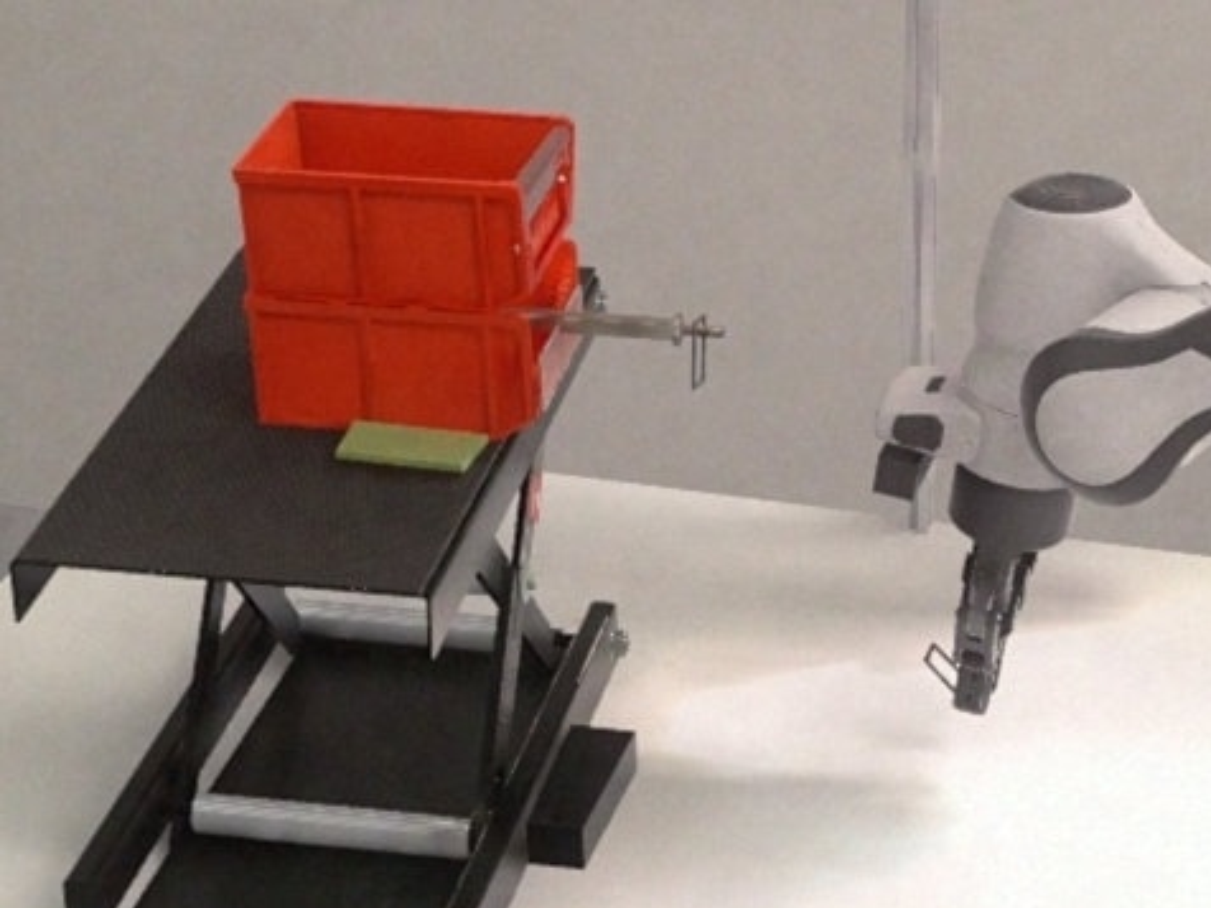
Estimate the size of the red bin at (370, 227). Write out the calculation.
Actual span ≈ 19.0 cm
Edge pixels: (239, 194), (571, 216)
Span in pixels = sqrt((571 - 239)^2 + (216 - 194)^2) = 333 px
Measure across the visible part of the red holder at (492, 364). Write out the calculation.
Actual span ≈ 16.4 cm
Edge pixels: (254, 356), (539, 378)
Span in pixels = sqrt((539 - 254)^2 + (378 - 356)^2) = 286 px
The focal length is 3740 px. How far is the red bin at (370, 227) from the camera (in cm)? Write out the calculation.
Distance from the camera = focal length * actual span / span in pixels = 3740 * 19.0 / 333 = 213.4 cm
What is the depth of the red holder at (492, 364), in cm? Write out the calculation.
Distance from the camera = focal length * actual span / span in pixels = 3740 * 16.4 / 286 = 214.5 cm
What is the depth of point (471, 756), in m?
2.31
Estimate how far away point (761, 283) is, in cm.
381.9
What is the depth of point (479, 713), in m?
2.35
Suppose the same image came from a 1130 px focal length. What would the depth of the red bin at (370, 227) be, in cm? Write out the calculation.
Distance from the camera = focal length * actual span / span in pixels = 1130 * 19.0 / 333 = 64.5 cm
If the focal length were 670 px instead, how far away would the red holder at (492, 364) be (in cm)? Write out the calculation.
Distance from the camera = focal length * actual span / span in pixels = 670 * 16.4 / 286 = 38.4 cm
